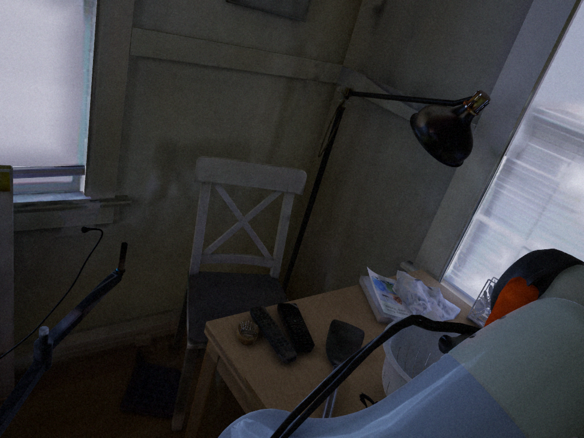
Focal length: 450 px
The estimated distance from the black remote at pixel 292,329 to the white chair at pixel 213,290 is 0.63 meters.
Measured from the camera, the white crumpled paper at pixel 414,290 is 1.42 meters away.
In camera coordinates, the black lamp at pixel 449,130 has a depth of 1.27 meters.
